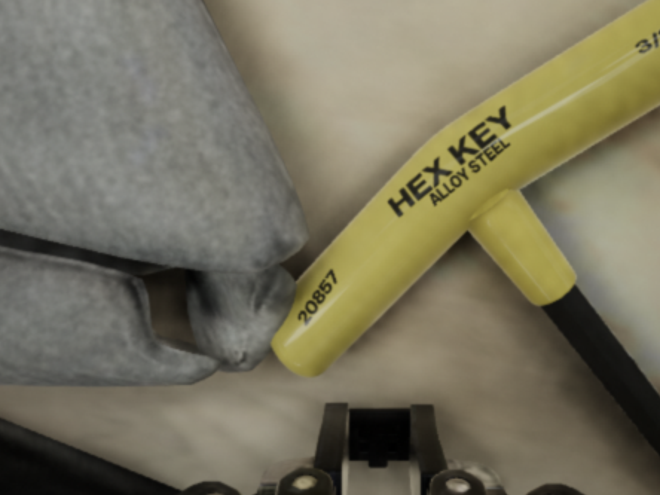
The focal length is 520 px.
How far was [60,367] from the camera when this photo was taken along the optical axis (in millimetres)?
118

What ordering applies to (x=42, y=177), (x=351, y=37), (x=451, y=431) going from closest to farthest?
(x=42, y=177)
(x=351, y=37)
(x=451, y=431)

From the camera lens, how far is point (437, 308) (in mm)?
144

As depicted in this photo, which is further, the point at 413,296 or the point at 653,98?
the point at 413,296

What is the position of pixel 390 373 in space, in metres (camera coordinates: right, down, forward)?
(0.018, 0.037, 0.150)

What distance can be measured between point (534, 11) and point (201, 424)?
14.6 cm

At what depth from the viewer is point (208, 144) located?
109 millimetres

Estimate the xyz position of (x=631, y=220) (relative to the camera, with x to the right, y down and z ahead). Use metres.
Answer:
(0.081, -0.007, 0.133)

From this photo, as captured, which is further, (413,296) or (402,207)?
(413,296)

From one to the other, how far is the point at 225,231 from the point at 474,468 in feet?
0.265

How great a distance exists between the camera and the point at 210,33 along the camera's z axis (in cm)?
11.6

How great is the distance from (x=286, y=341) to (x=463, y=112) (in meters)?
0.072

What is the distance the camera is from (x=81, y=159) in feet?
0.344

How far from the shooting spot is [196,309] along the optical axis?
0.453 feet

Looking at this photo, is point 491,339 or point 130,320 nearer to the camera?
point 130,320

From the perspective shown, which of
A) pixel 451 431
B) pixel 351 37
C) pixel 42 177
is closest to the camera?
pixel 42 177

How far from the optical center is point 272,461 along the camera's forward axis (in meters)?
0.161

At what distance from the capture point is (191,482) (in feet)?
0.543

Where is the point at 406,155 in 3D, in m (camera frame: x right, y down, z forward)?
(0.020, -0.024, 0.134)

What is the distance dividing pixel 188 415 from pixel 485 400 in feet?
0.293

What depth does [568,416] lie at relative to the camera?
0.150 metres

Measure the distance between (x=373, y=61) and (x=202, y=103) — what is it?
0.145ft

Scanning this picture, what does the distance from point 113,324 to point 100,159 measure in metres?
0.037
